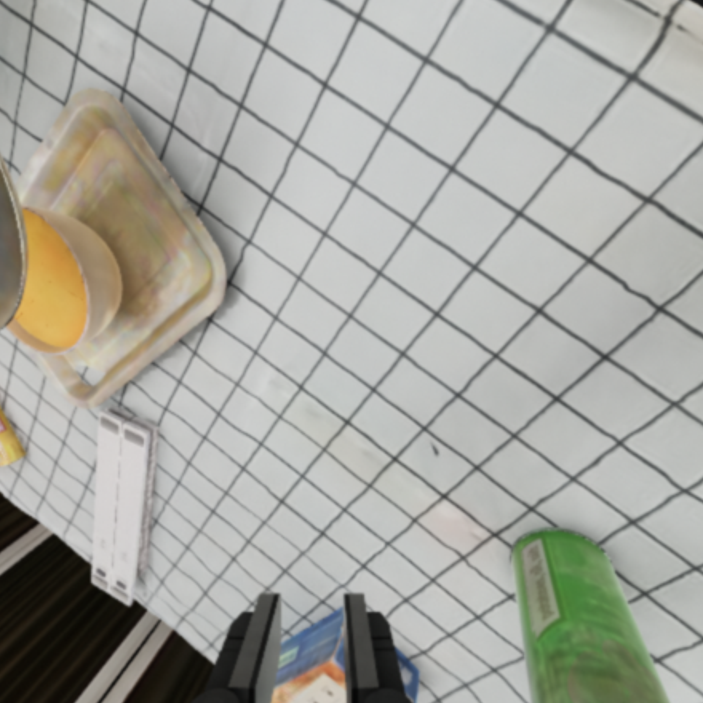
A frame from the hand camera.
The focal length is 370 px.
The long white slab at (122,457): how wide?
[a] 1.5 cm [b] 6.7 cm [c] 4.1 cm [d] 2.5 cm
b
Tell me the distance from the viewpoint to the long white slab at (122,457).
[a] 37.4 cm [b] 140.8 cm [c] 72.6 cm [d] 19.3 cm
a
